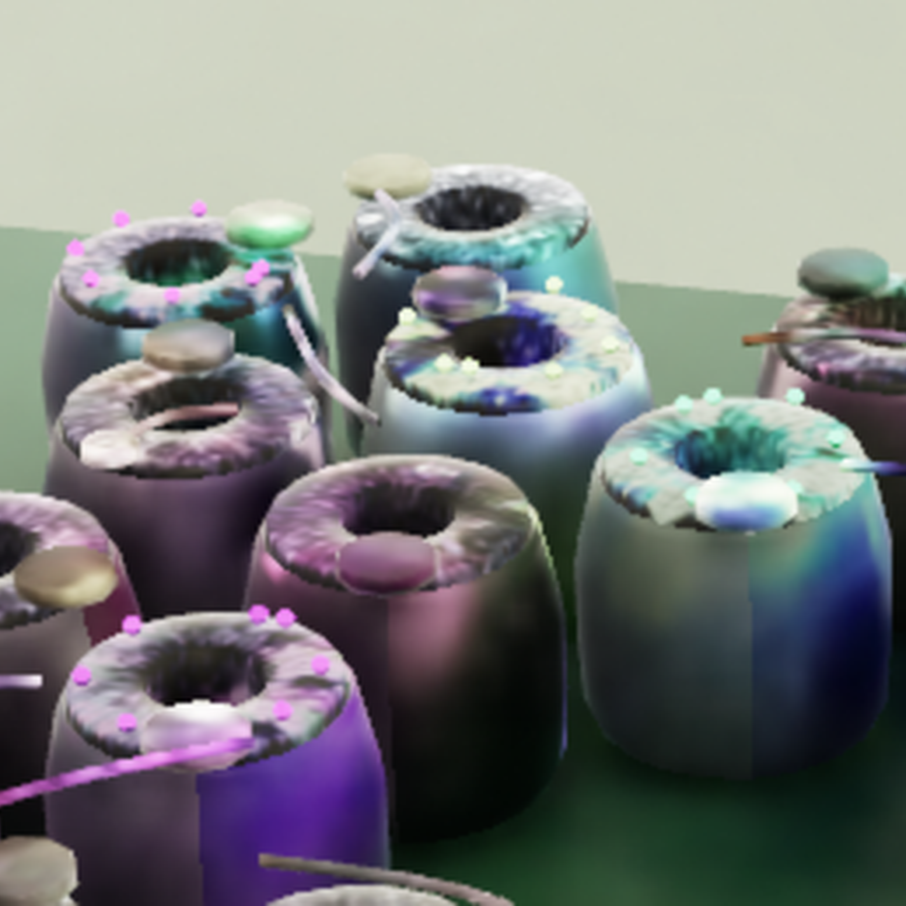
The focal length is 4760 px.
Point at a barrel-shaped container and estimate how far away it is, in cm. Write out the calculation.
Position in the image: (795, 631)
Opposite edges: (666, 768), (811, 409)
Apparent size = sqrt((811 - 666)**2 + (768 - 409)**2) = 387 px
Physical size ~ 6.4 cm
Distance from the camera = focal length * physical size / apparent size = 4760 * 6.4 / 387 = 78.7 cm
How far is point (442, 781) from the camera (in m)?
0.749
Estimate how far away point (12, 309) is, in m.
0.943
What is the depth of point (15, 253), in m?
0.967
